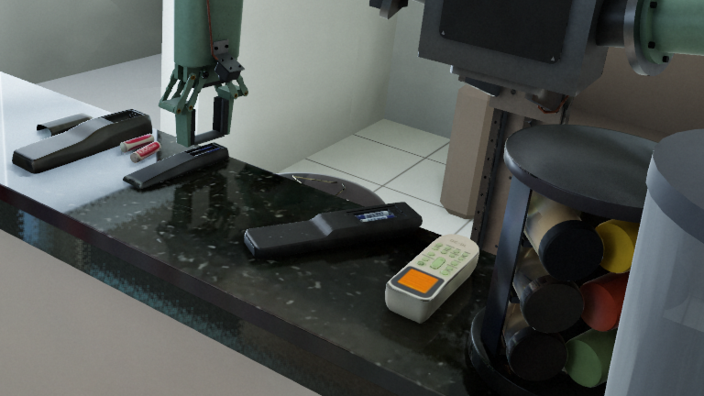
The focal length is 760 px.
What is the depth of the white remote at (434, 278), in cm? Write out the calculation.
True size ≈ 5.2 cm
Edge pixels: (414, 258), (450, 294)
Apparent size = √((450 − 414)² + (294 − 258)²) = 51 px
Depth = focal length × true size / apparent size = 760 × 5.2 / 51 = 77.5 cm
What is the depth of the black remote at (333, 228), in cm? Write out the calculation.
True size ≈ 21.1 cm
Edge pixels: (245, 243), (419, 215)
Apparent size = √((419 − 245)² + (243 − 215)²) = 176 px
Depth = focal length × true size / apparent size = 760 × 21.1 / 176 = 91.1 cm
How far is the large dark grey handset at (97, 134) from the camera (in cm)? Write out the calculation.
True size ≈ 19.8 cm
Edge pixels: (14, 164), (150, 116)
Apparent size = √((150 − 14)² + (164 − 116)²) = 144 px
Depth = focal length × true size / apparent size = 760 × 19.8 / 144 = 104.5 cm
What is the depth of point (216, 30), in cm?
95.6
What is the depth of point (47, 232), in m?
0.885
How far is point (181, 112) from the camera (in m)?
0.962
